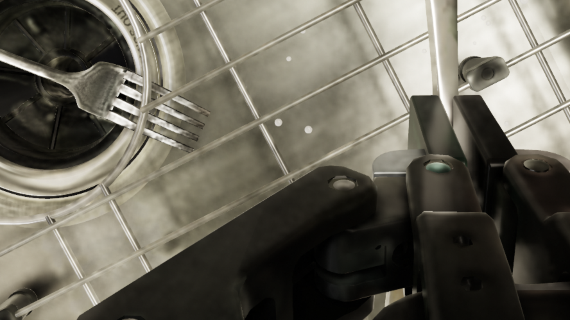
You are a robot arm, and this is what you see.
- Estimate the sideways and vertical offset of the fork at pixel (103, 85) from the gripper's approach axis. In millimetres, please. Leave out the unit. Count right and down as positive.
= -133, 41
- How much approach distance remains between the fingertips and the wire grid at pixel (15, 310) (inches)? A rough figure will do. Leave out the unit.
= 3
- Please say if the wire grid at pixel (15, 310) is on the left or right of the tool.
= left
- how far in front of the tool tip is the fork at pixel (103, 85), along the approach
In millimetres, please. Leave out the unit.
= 136
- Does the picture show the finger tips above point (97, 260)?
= yes
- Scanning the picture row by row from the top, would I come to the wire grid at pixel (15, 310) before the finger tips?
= no
